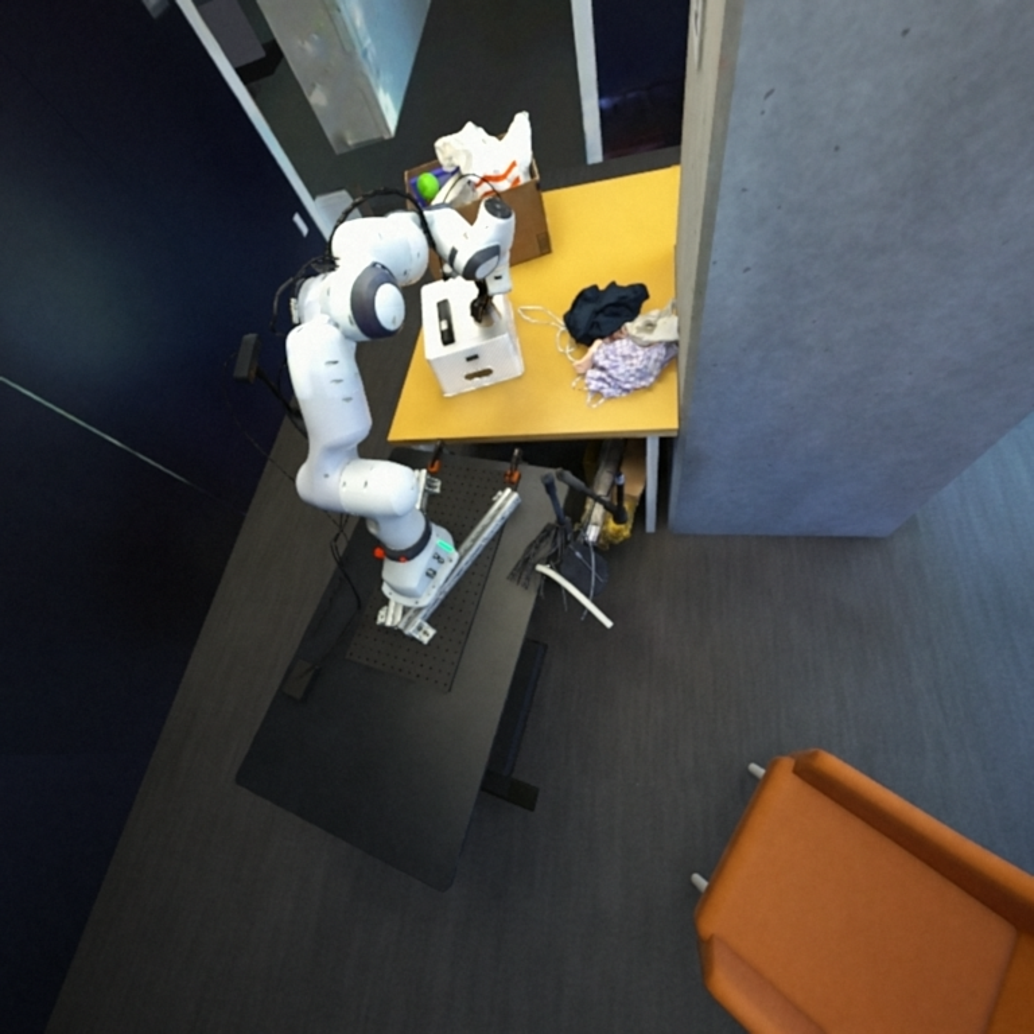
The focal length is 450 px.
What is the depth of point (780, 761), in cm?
111.1
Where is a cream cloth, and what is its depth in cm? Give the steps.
Position in the image: (655, 323)
Edges: (633, 343), (678, 318)
Size in pixels = sqrt((678 - 633)^2 + (343 - 318)^2) = 51 px
True size: about 15.3 cm
Depth = focal length * true size / size in pixels = 450 * 15.3 / 51 = 135.0 cm
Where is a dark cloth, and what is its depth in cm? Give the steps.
Position in the image: (582, 318)
Edges: (566, 329), (645, 284)
Size in pixels = sqrt((645 - 566)^2 + (329 - 284)^2) = 91 px
True size: about 26.7 cm
Depth = focal length * true size / size in pixels = 450 * 26.7 / 91 = 132.0 cm
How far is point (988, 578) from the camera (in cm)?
153.5
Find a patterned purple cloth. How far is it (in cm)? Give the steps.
Position in the image: (624, 360)
Edges: (616, 342), (633, 390)
Size in pixels = sqrt((633 - 616)^2 + (390 - 342)^2) = 51 px
True size: about 15.0 cm
Depth = focal length * true size / size in pixels = 450 * 15.0 / 51 = 132.4 cm
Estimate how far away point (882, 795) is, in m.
0.911
